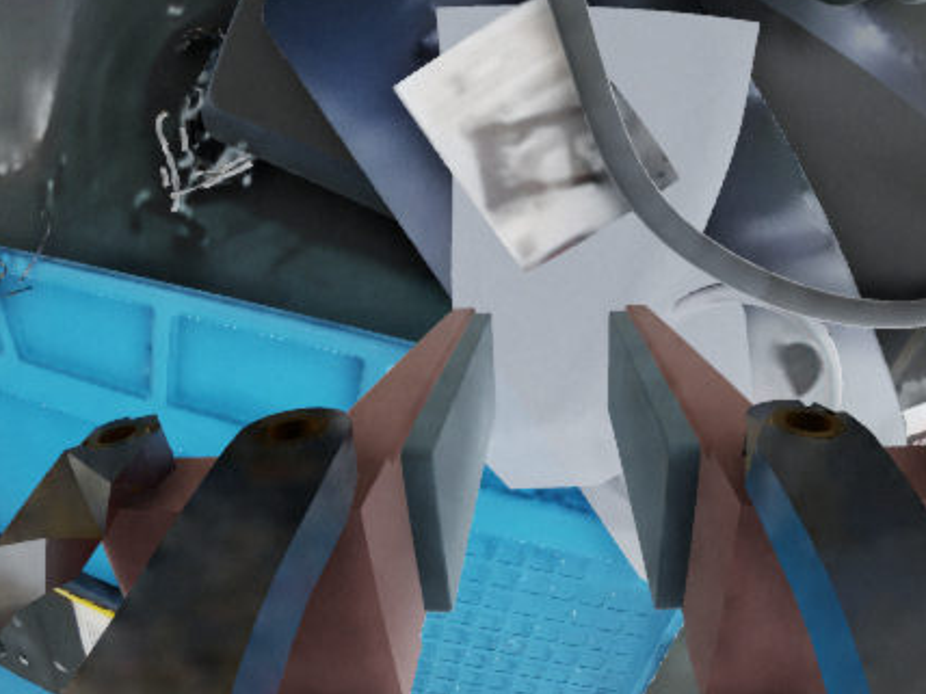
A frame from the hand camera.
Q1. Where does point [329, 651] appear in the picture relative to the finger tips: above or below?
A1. In the picture, point [329, 651] is below the finger tips.

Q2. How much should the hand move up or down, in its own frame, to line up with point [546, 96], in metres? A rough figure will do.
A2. It's 0.05 metres up.

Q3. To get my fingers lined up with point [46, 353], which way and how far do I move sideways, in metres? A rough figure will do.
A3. 0.14 metres left, approximately.

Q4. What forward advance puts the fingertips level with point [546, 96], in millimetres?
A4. 10 millimetres more.

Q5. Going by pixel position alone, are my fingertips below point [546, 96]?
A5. Yes.

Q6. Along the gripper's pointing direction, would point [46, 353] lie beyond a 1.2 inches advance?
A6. No.

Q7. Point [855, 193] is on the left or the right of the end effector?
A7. Looks like right.

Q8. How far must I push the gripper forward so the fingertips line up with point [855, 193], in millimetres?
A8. 16 millimetres from the fingertips.

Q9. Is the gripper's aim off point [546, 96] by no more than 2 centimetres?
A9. No.

